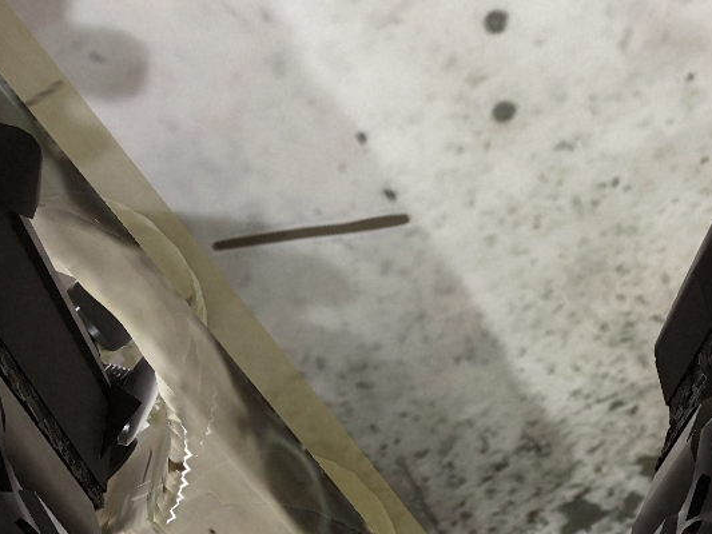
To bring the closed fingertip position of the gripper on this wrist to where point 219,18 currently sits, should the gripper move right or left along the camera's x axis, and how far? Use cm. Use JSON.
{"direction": "left", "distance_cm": 4.7}

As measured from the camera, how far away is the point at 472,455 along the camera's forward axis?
26.7cm

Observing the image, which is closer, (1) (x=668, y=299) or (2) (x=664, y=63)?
(2) (x=664, y=63)

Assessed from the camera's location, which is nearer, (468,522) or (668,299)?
(668,299)

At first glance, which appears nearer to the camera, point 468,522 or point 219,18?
point 219,18

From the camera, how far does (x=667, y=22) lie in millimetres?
212

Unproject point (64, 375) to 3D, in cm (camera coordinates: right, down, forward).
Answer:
(-4.5, 1.7, 11.0)

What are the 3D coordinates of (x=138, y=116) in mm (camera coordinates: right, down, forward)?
(-70, -49, 230)

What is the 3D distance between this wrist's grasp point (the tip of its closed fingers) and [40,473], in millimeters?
72

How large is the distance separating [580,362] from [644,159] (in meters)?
0.07

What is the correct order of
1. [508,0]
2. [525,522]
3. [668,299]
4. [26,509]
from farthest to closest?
[525,522], [668,299], [508,0], [26,509]

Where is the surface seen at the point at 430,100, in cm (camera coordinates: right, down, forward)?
(2.4, -5.3, 22.3)

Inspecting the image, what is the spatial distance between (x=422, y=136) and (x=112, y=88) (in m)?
0.10

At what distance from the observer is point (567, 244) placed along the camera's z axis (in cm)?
23.7

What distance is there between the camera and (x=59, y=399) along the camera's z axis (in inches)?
4.20

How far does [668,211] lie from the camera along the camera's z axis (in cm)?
23.2

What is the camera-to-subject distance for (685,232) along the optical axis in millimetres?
234

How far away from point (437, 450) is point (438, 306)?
6.0cm

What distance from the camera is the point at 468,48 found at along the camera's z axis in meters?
0.22

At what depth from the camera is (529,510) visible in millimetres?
275

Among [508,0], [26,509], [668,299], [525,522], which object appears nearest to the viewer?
[26,509]

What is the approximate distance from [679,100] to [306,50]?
119mm

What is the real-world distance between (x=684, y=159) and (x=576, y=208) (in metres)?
0.04

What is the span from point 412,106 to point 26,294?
0.15 meters

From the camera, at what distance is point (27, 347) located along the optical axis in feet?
0.32

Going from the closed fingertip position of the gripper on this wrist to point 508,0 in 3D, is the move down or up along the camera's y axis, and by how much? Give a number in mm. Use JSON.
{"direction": "up", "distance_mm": 68}

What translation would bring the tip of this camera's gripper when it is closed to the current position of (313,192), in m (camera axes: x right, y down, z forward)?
(-0.019, -0.012, 0.105)
